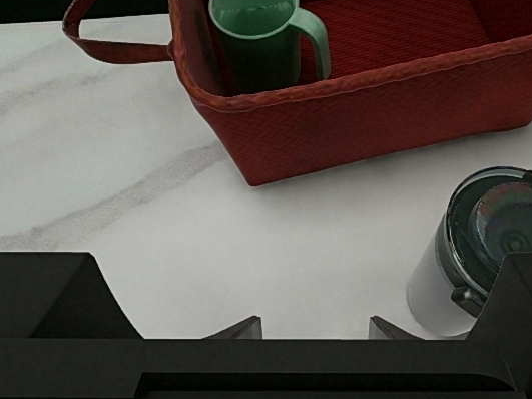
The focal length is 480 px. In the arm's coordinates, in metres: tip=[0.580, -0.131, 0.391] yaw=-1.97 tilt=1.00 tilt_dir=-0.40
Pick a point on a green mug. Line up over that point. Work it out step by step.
Green mug: pixel (252, 27)
Where the gripper would land: (321, 370)
Gap right in the picture ≈ -0.076 m
Gap up in the picture ≈ 0.345 m
Picture right, in the arm's axes = (cos(yaw), sin(yaw)) = (cos(-1.97), sin(-1.97)) = (-0.389, -0.921)
Picture up, in the arm's axes = (-sin(yaw), cos(yaw)) = (0.921, -0.389)
Move = gap right × picture right + gap up × picture up = -0.076 × (-0.389, -0.921) + 0.345 × (0.921, -0.389) = (0.347, -0.064) m
Target = tip + move = (0.580, -0.131) + (0.347, -0.064) = (0.927, -0.195) m
Length of the move = √(0.347² + (-0.064)²) = 0.353 m
Lined up before the move (within 0.02 m)? 0.353 ≥ 0.02, so no
